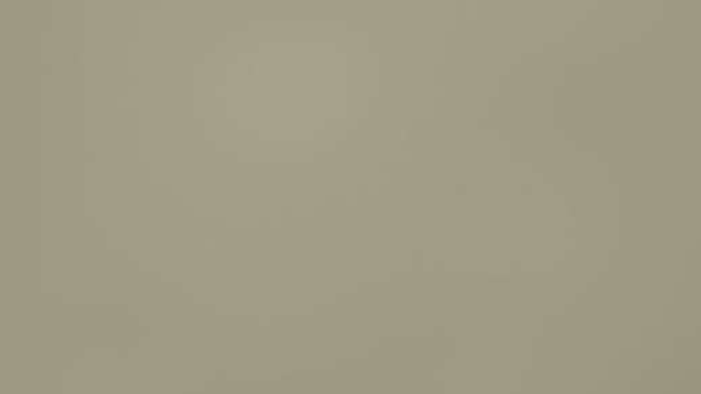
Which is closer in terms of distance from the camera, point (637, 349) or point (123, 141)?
point (123, 141)

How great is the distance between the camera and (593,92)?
881 millimetres

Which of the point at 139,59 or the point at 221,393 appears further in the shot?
the point at 221,393

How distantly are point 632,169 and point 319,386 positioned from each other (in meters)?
0.200

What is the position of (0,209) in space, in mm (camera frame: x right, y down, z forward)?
(-163, 6, 925)

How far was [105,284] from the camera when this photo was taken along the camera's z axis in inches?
37.53

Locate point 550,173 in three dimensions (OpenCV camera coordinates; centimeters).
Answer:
(9.2, -1.1, 91.0)

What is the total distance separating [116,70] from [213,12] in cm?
5.4

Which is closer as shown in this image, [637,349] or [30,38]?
[30,38]

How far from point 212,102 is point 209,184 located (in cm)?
4.7

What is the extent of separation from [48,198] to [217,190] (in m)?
0.079

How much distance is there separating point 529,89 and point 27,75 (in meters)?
0.223

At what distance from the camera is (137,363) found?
98.5 cm

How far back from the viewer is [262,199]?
92.0cm

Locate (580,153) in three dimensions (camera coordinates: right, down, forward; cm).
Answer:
(10.5, -2.0, 90.3)

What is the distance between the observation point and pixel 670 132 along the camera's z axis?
895 millimetres

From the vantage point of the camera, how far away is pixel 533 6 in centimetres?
85.3

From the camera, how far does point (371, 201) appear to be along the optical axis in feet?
3.019

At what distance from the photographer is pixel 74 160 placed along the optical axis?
90.7 cm

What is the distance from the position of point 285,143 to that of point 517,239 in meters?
0.122

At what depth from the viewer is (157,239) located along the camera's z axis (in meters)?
0.936
